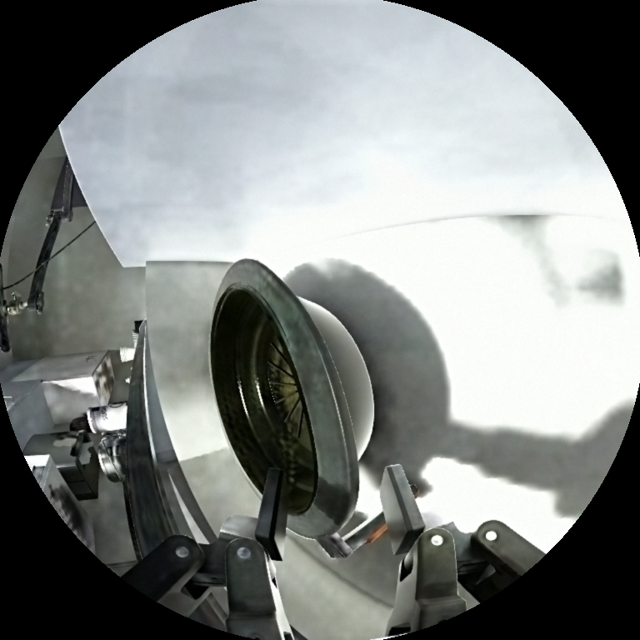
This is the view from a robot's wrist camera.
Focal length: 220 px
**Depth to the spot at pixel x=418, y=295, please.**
0.109 m.

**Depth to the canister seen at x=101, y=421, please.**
0.359 m.

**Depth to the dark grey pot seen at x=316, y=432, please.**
0.073 m.

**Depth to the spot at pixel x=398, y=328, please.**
0.119 m.

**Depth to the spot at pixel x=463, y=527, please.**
0.080 m.

